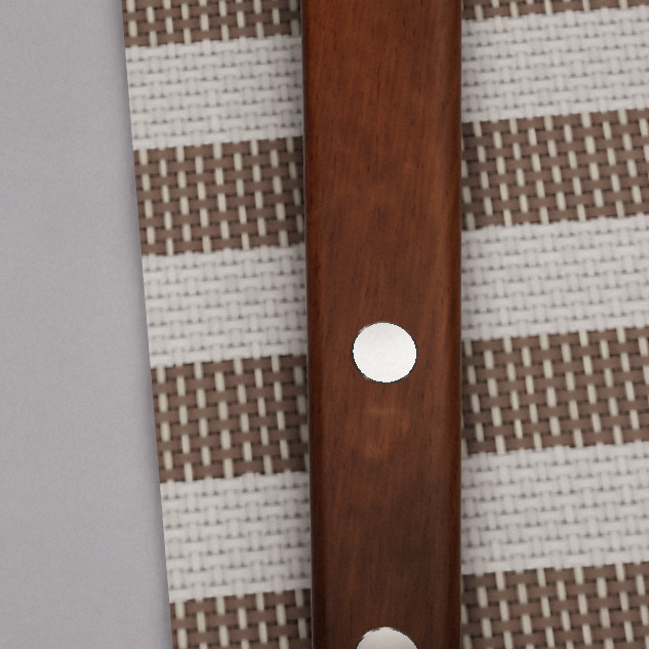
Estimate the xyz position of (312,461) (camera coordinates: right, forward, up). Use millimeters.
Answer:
(-1, 140, -12)

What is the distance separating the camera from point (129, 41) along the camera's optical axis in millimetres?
162

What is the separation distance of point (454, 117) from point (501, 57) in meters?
0.02

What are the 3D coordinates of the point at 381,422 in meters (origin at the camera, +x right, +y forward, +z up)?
(0.005, 0.140, -0.009)

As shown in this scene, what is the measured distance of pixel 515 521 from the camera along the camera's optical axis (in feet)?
0.49

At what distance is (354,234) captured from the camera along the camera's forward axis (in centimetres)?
14.5

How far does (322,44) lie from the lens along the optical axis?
0.490ft

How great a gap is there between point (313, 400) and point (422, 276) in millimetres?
15

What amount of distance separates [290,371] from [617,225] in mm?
37

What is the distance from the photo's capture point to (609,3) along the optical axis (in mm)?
164

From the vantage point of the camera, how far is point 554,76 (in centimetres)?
16.2

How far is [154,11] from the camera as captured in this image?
163mm

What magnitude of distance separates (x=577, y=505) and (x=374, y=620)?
27mm

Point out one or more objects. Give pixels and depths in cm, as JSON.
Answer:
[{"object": "knife", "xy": [386, 491], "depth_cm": 13.9}]

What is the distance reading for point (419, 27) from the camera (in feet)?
0.49
